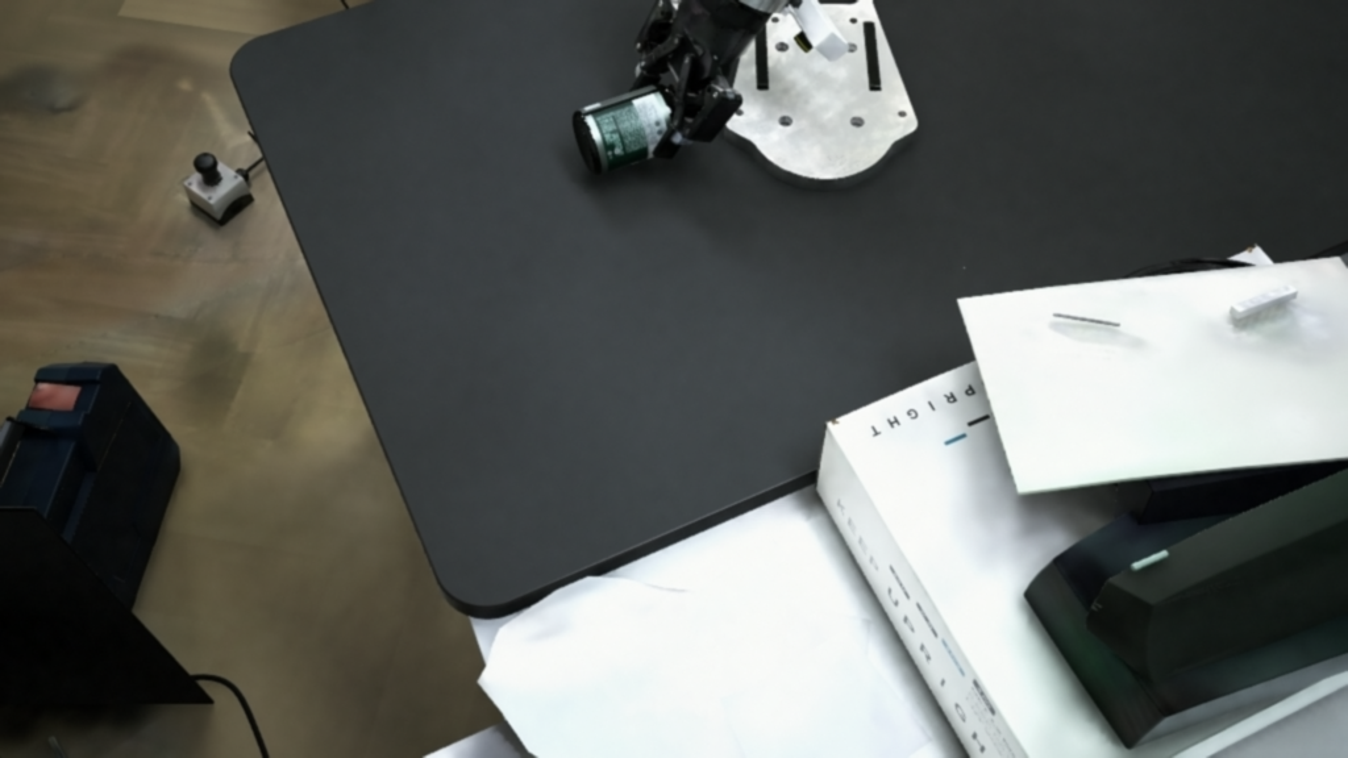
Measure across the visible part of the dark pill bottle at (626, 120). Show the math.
Real span ≈ 6.4 cm
Edge pixels: (618, 96), (640, 161)
Apparent span = √((640 − 618)² + (161 − 96)²) = 69 px
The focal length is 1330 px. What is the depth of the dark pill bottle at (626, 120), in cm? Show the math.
Depth = focal length × real span / apparent span = 1330 × 6.4 / 69 = 123.4 cm
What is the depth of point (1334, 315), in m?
1.00
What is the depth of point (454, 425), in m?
1.15
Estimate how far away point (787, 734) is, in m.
1.03
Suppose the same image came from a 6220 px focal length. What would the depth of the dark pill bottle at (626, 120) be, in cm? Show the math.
Depth = focal length × real span / apparent span = 6220 × 6.4 / 69 = 576.9 cm
